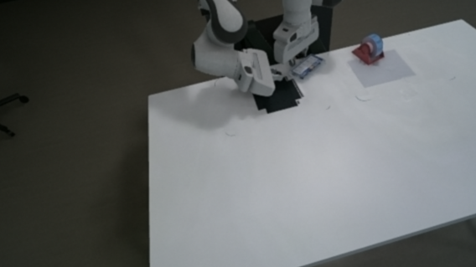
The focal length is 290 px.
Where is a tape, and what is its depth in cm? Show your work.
Location: (369, 48)
Edge pixels: (362, 41), (381, 59)
Size in pixels = sqrt((381 - 362)**2 + (59 - 41)**2) = 26 px
True size ~ 9.2 cm
Distance = focal length * true size / size in pixels = 290 * 9.2 / 26 = 102.6 cm
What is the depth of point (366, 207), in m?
0.695
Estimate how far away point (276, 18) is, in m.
1.803
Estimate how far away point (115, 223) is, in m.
1.555
